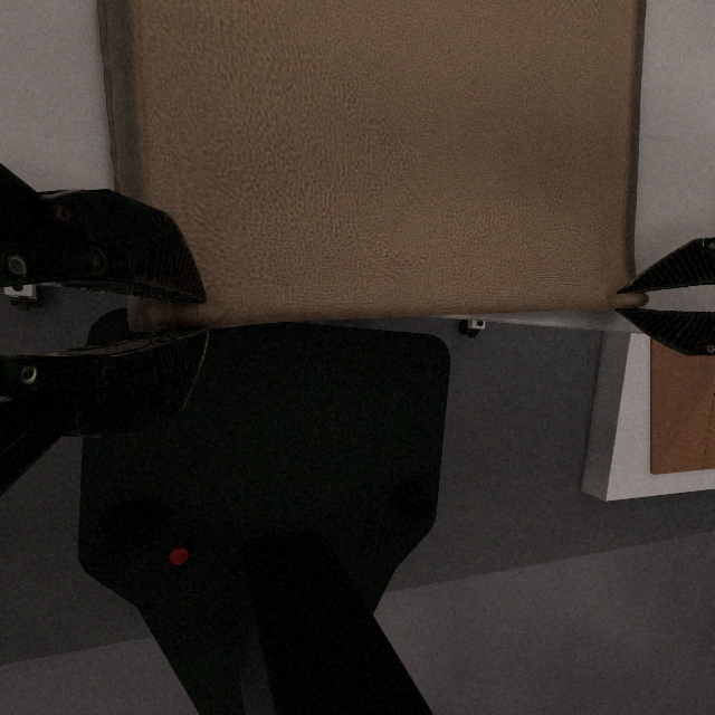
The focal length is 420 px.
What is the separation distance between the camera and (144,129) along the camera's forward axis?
192mm

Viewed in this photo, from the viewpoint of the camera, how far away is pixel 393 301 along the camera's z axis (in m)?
0.242

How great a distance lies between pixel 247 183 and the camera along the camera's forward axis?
211mm

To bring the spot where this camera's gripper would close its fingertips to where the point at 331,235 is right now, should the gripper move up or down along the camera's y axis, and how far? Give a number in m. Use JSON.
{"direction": "up", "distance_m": 0.046}

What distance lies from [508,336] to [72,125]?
4.019ft

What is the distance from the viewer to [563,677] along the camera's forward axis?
4.842 feet

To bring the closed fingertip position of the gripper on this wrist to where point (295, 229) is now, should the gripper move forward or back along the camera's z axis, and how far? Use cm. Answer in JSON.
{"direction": "forward", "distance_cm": 2.5}

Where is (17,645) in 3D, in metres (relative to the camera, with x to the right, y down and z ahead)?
(-0.700, 0.592, 0.870)

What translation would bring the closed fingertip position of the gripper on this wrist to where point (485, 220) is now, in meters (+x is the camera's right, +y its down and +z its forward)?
(0.156, -0.066, 0.068)

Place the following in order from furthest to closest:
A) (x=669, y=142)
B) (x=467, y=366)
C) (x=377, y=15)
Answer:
1. (x=467, y=366)
2. (x=669, y=142)
3. (x=377, y=15)

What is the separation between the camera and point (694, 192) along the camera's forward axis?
0.341 meters

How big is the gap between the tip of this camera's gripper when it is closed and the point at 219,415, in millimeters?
500

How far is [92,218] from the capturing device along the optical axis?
0.363 feet

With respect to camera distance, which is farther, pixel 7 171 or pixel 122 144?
pixel 122 144

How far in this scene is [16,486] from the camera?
2.778 feet

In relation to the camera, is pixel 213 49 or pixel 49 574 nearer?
pixel 213 49

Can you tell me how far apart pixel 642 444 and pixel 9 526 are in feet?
5.629

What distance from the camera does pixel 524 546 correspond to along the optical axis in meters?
1.358

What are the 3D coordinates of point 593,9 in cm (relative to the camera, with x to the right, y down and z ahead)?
(15.6, -23.0, 28.0)

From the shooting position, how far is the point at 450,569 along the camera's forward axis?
49.54 inches

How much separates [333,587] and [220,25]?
0.630 meters

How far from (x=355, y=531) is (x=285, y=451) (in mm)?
208

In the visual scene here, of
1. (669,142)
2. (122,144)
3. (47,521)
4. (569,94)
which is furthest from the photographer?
(47,521)

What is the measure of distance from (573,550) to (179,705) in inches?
49.21

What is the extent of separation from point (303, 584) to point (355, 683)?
0.578 ft

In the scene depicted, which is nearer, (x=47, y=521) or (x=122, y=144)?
(x=122, y=144)

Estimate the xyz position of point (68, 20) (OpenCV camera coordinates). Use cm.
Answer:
(-12.4, -14.5, 18.2)
